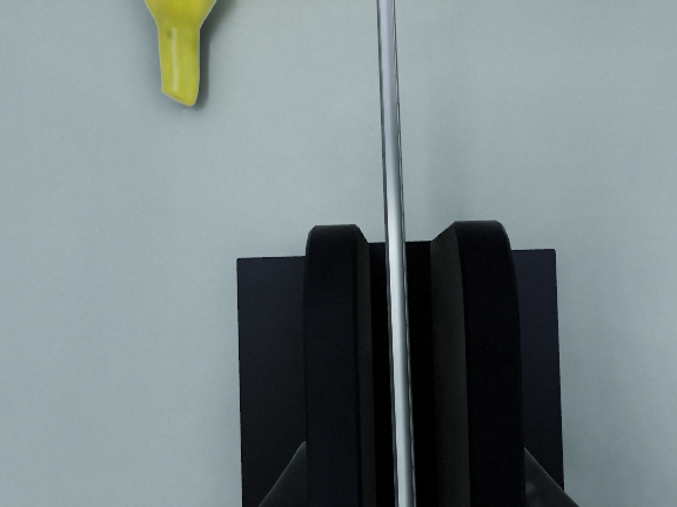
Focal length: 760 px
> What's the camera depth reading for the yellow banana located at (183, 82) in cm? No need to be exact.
About 24 centimeters.
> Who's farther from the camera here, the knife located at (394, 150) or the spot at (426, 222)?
It would be the spot at (426, 222).
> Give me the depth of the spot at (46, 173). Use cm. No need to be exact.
Depth: 25 centimeters.
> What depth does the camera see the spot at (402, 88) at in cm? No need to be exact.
24 centimeters, roughly.
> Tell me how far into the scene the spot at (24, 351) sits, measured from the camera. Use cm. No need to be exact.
I'd say 25 centimeters.
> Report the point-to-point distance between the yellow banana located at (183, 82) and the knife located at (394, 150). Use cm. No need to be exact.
It comes to 18 centimeters.
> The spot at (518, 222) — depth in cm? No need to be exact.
Around 24 centimeters.
